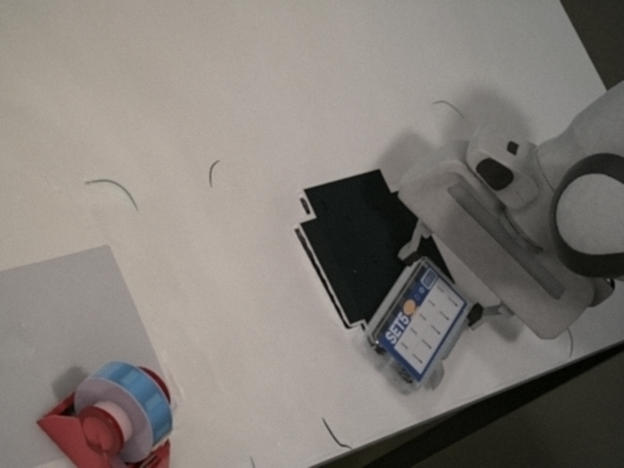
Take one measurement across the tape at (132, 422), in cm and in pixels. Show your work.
Physical size ≈ 10.0 cm
Opposite edges: (45, 414), (172, 414)
Size in pixels = 172 − 45 = 127 px
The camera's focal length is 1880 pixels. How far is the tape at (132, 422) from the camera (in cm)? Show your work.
Distance = focal length × physical size ÷ size in pixels = 1880 × 10.0 ÷ 127 = 148.0 cm
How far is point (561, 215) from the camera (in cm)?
149.4
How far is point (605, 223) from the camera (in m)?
1.470
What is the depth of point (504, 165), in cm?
161.3
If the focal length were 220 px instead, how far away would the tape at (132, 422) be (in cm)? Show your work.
Distance = focal length × physical size ÷ size in pixels = 220 × 10.0 ÷ 127 = 17.3 cm
